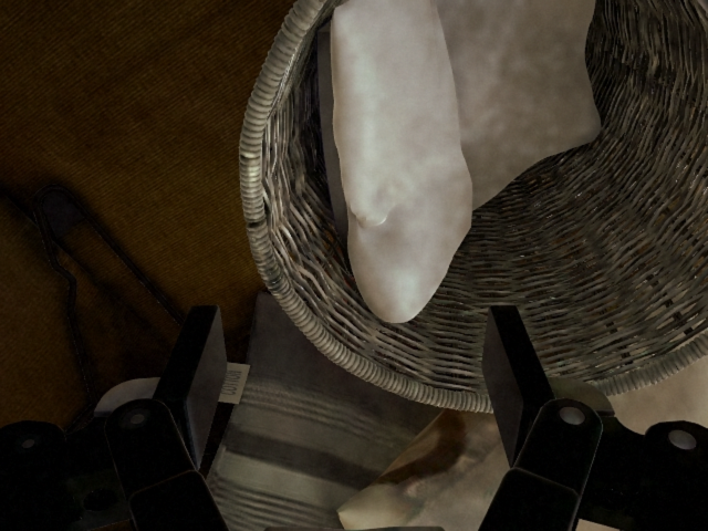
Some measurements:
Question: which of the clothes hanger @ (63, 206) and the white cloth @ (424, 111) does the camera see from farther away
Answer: The clothes hanger.

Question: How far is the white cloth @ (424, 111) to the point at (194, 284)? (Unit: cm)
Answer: 40.3 centimeters.

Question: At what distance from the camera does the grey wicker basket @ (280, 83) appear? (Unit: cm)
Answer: 26.8 centimeters.

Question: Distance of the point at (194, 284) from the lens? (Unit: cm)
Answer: 64.9 centimeters.

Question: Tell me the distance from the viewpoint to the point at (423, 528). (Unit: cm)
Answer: 10.0 centimeters.

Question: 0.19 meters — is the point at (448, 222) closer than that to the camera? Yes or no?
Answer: No.

